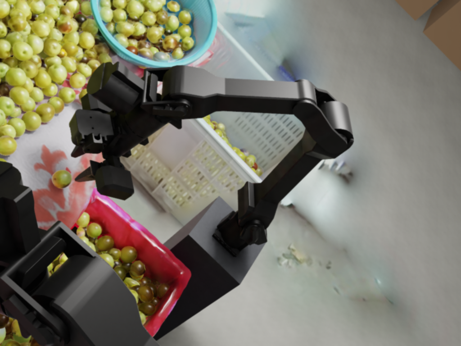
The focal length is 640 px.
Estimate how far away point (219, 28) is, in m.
1.763
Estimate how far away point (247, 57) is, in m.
1.766
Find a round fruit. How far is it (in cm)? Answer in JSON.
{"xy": [61, 176], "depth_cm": 108.4}
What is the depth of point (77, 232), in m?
1.227
